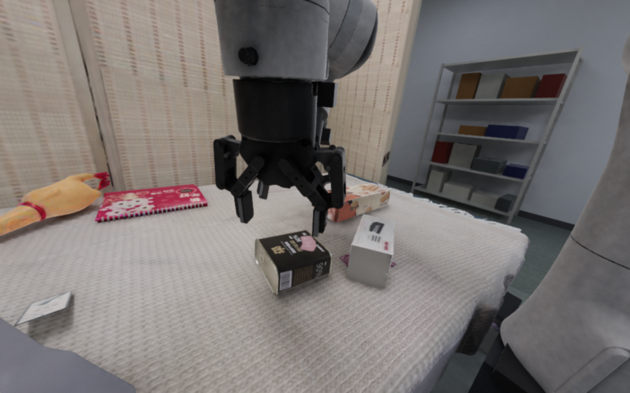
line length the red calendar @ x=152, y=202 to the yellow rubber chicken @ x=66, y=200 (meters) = 0.141
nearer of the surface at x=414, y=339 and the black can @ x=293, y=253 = surface at x=414, y=339
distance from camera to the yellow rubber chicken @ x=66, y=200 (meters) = 0.439
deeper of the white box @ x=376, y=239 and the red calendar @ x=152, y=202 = red calendar
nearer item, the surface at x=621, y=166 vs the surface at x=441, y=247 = surface at x=621, y=166
